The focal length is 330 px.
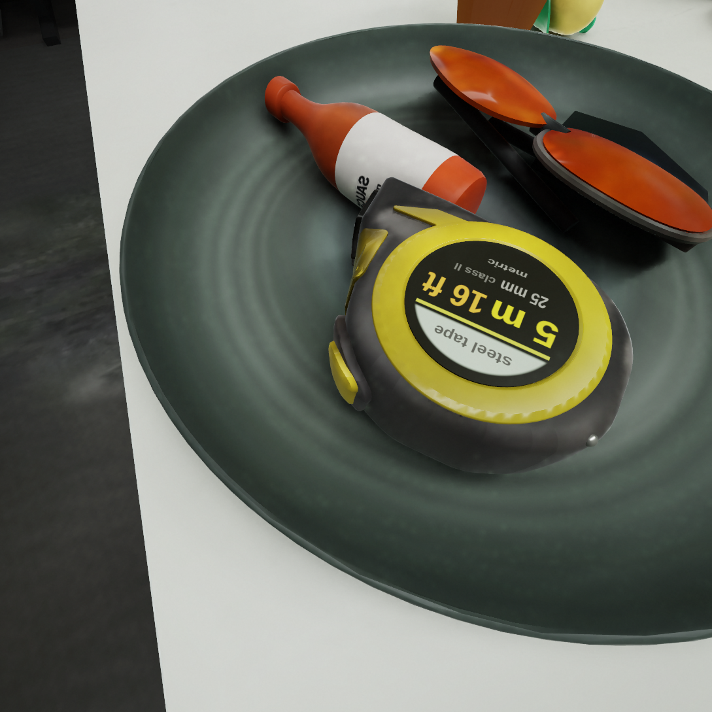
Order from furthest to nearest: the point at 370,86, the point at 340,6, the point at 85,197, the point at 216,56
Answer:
the point at 85,197 → the point at 340,6 → the point at 216,56 → the point at 370,86

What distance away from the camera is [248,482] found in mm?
75

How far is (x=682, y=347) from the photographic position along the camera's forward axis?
119mm

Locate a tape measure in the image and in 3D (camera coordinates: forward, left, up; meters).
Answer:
[527,348], at (0.074, -0.039, 0.002)

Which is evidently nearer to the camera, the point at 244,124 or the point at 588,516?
the point at 588,516

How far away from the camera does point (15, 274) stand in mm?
1073

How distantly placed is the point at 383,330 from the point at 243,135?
0.137 m

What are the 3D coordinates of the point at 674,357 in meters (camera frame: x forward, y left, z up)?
(0.118, -0.113, 0.000)

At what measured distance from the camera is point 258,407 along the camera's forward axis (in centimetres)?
10.0

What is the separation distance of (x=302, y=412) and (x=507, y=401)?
61 millimetres

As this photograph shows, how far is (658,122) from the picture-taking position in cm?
15.3

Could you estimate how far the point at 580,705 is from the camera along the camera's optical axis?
87 mm

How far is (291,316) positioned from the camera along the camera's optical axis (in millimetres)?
123

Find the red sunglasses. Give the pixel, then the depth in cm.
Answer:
(677,203), 11.3 cm

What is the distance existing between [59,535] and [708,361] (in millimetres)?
1114

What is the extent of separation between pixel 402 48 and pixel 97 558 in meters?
1.041

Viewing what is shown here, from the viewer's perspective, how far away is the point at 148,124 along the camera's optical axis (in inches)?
7.29

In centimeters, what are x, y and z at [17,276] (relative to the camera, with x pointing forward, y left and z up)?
(107.0, 112.2, 27.0)

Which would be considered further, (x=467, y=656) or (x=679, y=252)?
(x=679, y=252)
